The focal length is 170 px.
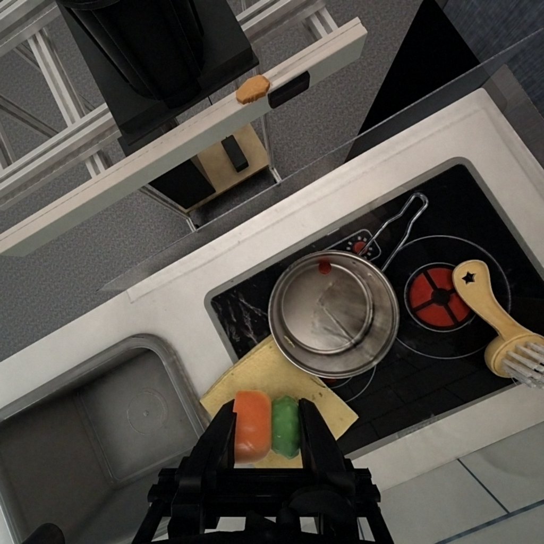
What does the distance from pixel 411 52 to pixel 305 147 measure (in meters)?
0.63

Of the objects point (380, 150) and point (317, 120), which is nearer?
point (380, 150)

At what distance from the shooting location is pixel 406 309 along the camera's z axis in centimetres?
15.3

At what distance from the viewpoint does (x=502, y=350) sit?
0.13 meters

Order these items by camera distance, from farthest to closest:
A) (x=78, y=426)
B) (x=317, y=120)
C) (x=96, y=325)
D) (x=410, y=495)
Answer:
(x=317, y=120)
(x=78, y=426)
(x=96, y=325)
(x=410, y=495)

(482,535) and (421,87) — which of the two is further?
(421,87)

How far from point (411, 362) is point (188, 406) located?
0.21m

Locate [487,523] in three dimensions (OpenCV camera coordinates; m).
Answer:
(0.144, 0.168, 0.115)

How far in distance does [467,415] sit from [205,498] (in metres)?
0.21

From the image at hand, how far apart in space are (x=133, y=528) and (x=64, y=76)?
55.2 cm

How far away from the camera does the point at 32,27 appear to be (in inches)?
8.79

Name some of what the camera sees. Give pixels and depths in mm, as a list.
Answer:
- silver metal pan (364,307): 155 mm
- yellow brush (518,350): 129 mm

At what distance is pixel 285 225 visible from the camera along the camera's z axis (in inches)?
6.71

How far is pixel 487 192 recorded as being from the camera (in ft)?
0.49

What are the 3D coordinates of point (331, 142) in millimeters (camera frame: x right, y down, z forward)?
(279, -612, 811)

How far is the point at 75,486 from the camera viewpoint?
217 millimetres

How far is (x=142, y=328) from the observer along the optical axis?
0.591 feet

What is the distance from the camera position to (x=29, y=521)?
185 mm
